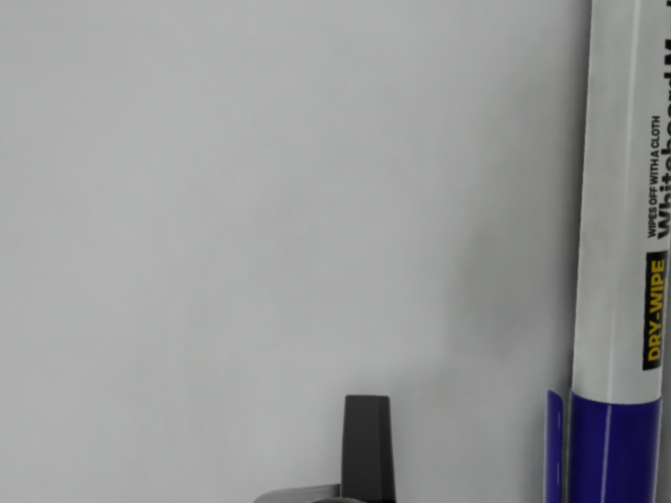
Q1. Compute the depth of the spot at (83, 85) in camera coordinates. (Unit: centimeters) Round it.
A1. 19 centimeters

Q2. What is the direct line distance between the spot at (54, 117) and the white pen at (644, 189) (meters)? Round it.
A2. 0.10 meters

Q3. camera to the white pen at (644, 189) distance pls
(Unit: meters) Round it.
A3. 0.17 meters

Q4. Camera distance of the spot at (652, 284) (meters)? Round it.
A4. 0.17 meters

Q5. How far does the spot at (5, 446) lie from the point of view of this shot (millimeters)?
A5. 197 millimeters

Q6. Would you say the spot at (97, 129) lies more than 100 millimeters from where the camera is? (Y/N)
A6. Y

